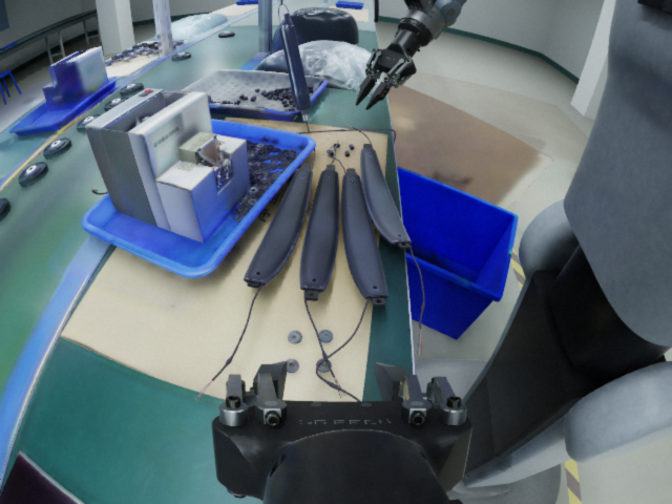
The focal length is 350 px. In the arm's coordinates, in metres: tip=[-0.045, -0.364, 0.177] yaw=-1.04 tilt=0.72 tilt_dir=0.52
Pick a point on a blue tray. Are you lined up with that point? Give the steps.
Blue tray: at (184, 260)
Spot straight below the gripper: (324, 410)
Error right in the image: about -0.176 m
Error up in the image: about 0.173 m
Image right, in the arm's axes = (cos(yaw), sin(yaw)) = (cos(-1.04), sin(-1.04)) = (0.506, -0.862)
Image up, in the arm's axes = (-sin(yaw), cos(yaw)) = (0.862, 0.506)
Move = error right * image right + error up * image up = -0.176 * (0.506, -0.862) + 0.173 * (0.862, 0.506) = (0.060, 0.239) m
New position = tip + move = (-0.045, -0.364) + (0.060, 0.239) = (0.015, -0.125) m
Distance to move = sqrt(0.060^2 + 0.239^2) = 0.246 m
Lined up (within 0.02 m)? 0.246 >= 0.02, so no
